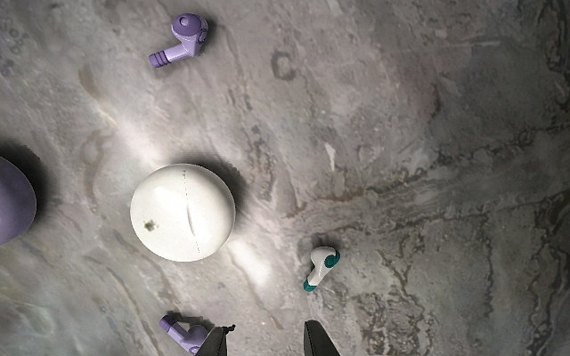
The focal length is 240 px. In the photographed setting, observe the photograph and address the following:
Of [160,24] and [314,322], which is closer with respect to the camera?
[314,322]

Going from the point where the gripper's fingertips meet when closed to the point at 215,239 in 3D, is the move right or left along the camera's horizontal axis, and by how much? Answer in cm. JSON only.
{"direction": "left", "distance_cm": 2.7}

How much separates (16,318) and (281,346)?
0.16 metres

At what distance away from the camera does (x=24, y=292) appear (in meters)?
0.14

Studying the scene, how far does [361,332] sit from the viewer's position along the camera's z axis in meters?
0.16

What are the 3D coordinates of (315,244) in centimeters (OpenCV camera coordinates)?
(1.8, 3.9, 14.1)

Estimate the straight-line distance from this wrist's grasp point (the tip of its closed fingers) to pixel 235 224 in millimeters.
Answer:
62

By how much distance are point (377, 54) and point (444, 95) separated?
41 millimetres

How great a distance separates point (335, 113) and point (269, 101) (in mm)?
34

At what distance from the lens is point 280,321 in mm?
153

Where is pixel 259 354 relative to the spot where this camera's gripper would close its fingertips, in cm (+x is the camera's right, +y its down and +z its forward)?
(-1.0, 5.8, 7.1)

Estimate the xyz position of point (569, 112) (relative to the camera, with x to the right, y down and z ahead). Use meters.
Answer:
(0.151, -0.035, 0.128)

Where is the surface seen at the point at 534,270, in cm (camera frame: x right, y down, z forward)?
(15.5, 5.7, 15.0)

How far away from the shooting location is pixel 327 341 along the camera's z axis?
0.07 meters

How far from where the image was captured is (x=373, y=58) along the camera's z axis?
11.8 centimetres

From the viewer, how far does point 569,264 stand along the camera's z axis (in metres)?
0.15

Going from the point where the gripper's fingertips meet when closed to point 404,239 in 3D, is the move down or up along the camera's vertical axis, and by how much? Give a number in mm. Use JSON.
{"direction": "up", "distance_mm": 20}

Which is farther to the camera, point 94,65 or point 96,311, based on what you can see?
point 96,311

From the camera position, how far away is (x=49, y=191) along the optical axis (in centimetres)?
12.8

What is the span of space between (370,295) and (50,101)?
203 mm

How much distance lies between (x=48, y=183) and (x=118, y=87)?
6.5cm

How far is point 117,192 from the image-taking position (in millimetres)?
129

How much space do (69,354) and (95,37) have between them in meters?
0.19

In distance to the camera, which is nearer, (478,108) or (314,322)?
(314,322)

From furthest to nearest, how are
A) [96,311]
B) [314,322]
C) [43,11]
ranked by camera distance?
[96,311] > [43,11] > [314,322]

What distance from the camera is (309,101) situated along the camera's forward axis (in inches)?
4.81

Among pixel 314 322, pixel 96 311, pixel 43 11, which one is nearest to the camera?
pixel 314 322
